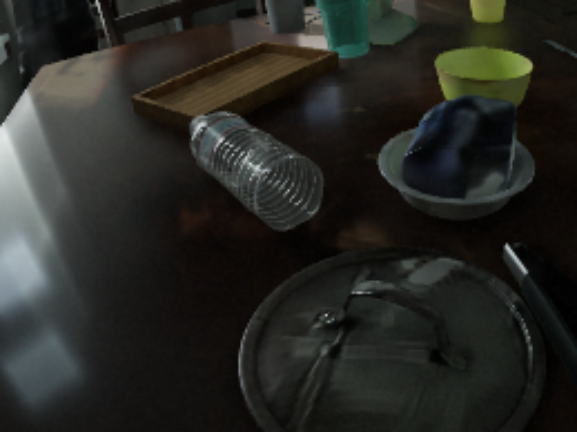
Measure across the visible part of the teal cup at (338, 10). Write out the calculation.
Physical span ≈ 7.0 cm
Edge pixels: (320, 12), (367, 7)
Span in pixels = √((367 − 320)² + (12 − 7)²) = 47 px
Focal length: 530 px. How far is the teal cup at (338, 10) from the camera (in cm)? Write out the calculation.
Distance = focal length × physical span ÷ span in pixels = 530 × 7.0 ÷ 47 = 78.9 cm
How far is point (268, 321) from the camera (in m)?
0.350
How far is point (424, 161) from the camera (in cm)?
41.1
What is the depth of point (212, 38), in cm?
102.0
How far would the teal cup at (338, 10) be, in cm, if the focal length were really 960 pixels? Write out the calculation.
Distance = focal length × physical span ÷ span in pixels = 960 × 7.0 ÷ 47 = 143.0 cm
